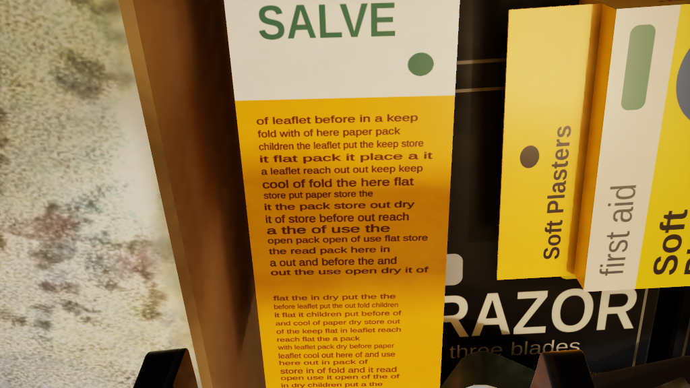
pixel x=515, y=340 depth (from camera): 21.1 cm
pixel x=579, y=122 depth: 15.9 cm
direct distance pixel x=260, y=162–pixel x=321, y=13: 3.5 cm
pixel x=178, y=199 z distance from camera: 15.3 cm
